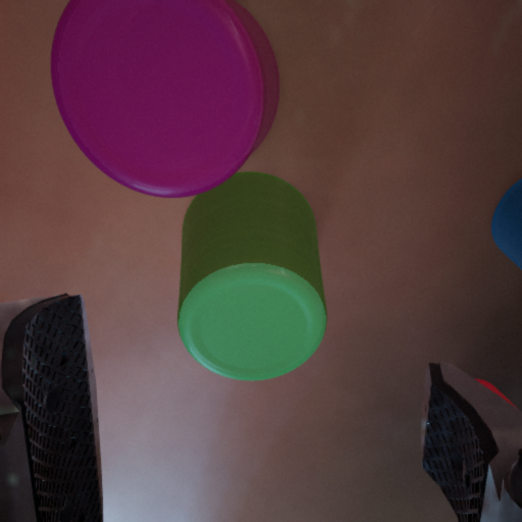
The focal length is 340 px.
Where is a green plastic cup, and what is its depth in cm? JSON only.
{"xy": [231, 299], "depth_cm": 11.9}
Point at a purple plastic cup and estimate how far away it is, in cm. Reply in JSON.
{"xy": [145, 116], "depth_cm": 9.1}
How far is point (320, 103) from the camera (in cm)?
16.8
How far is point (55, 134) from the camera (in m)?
0.17
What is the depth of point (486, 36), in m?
0.16
